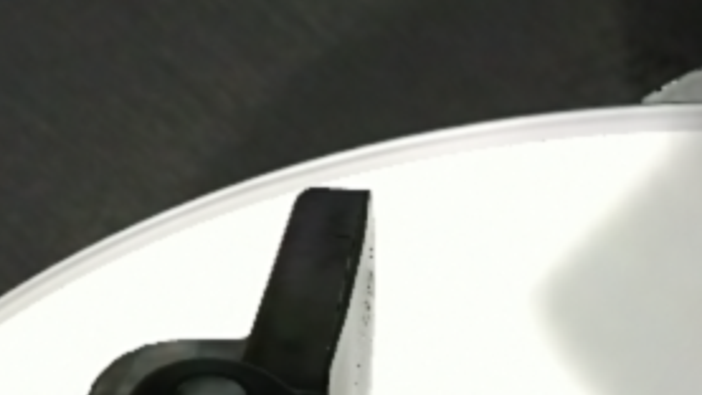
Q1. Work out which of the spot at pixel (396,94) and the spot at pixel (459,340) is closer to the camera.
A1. The spot at pixel (459,340) is the nearer one.

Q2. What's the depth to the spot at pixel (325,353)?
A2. The camera is 0.125 meters from the spot at pixel (325,353).

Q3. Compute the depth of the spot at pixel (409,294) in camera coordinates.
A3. 0.468 meters from the camera.

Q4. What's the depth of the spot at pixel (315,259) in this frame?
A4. Around 0.139 meters.

